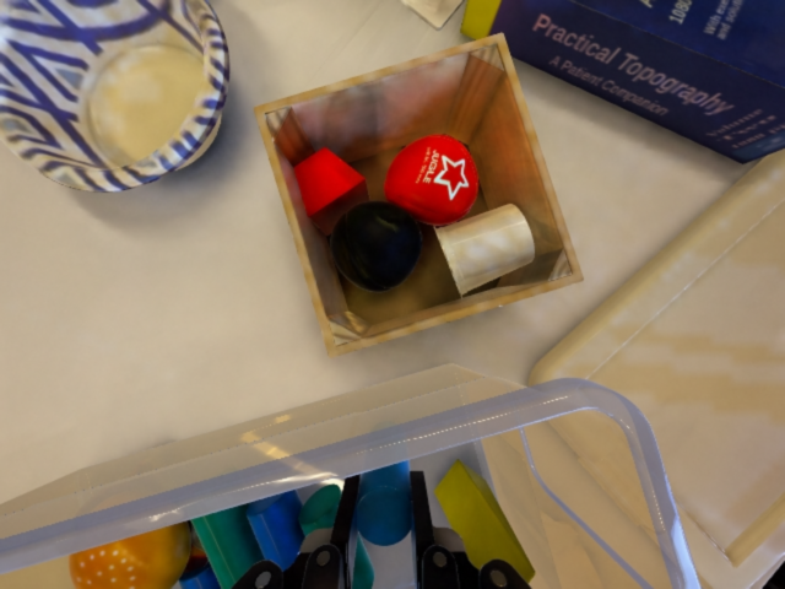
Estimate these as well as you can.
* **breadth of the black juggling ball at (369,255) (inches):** 2.0
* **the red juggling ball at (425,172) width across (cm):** 5.3
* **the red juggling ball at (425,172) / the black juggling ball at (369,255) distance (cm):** 5.4
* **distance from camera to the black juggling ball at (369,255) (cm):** 12.5
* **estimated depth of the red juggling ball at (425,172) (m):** 0.126
